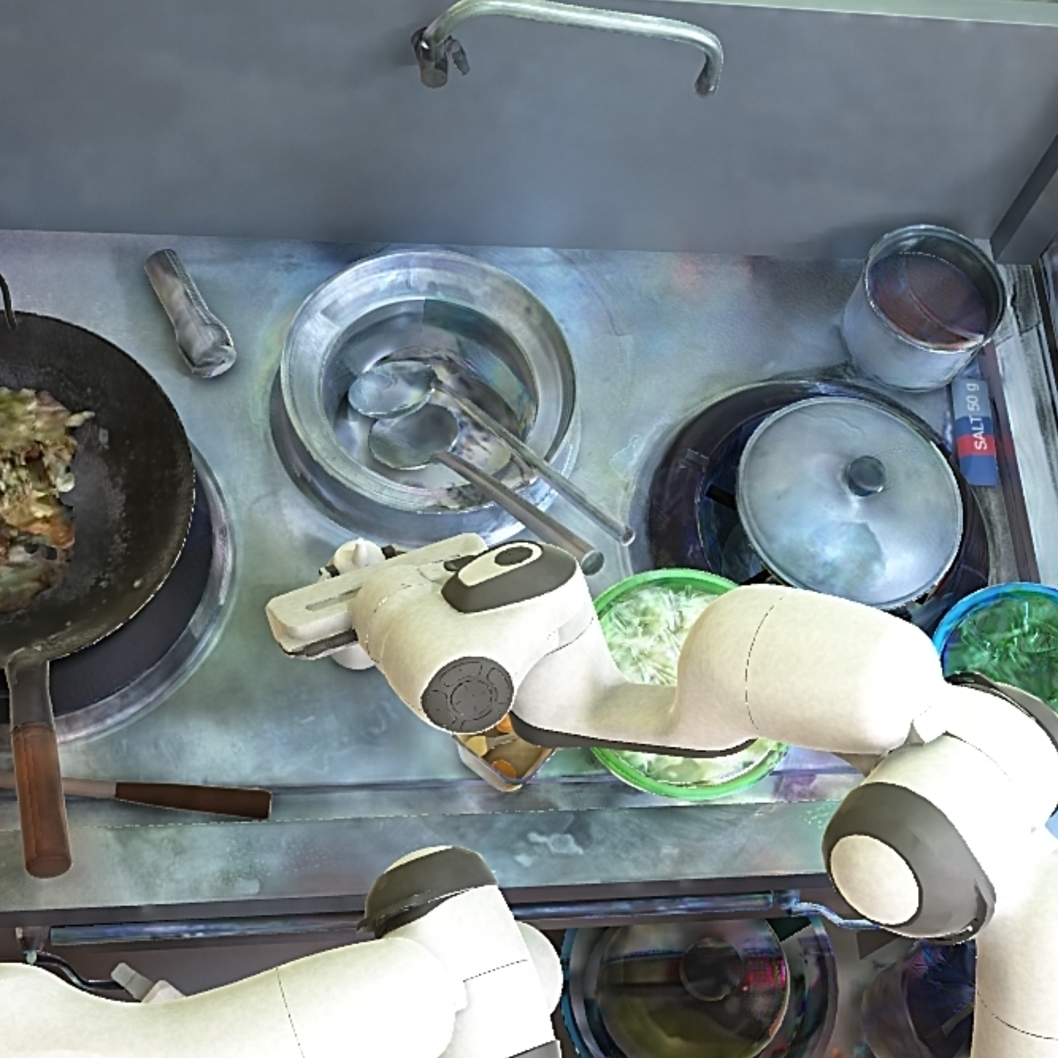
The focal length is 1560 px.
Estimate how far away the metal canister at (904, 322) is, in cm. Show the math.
Real span ~ 19.0 cm
Edge pixels: (863, 369), (975, 243)
Apparent span = sqrt((975 - 863)**2 + (369 - 243)**2) = 169 px
Depth = focal length * real span / apparent span = 1560 * 19.0 / 169 = 175.4 cm
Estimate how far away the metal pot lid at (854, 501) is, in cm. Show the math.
Real span ~ 25.0 cm
Edge pixels: (736, 470), (962, 529)
Apparent span = sqrt((962 - 736)**2 + (529 - 470)**2) = 234 px
Depth = focal length * real span / apparent span = 1560 * 25.0 / 234 = 166.7 cm
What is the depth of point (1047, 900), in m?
1.014
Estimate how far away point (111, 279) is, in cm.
169.4
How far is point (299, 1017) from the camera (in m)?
1.055
